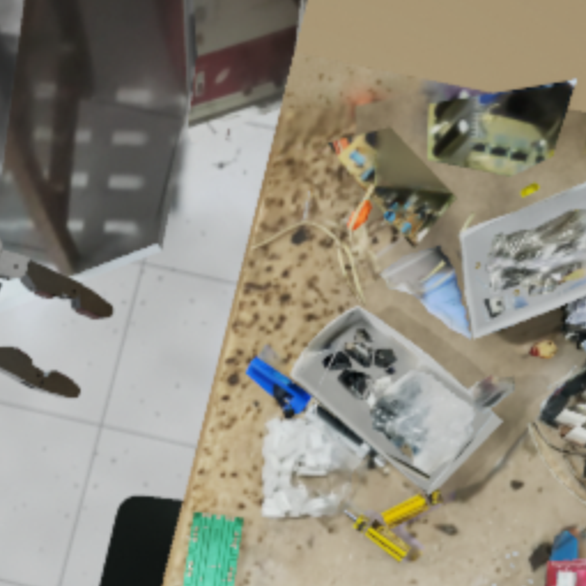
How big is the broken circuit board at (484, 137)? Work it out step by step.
Real size: about 14.4 cm
Edges: (427, 147), (562, 124)
Apparent size = sqrt((562 - 427)^2 + (147 - 124)^2) = 137 px
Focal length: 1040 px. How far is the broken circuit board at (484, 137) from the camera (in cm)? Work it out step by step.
Distance = focal length * real size / apparent size = 1040 * 14.4 / 137 = 109.3 cm
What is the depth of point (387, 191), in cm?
109.2
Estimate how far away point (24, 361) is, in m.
1.33
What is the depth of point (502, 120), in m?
1.10
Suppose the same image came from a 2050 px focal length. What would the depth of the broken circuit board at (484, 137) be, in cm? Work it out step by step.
Distance = focal length * real size / apparent size = 2050 * 14.4 / 137 = 215.5 cm
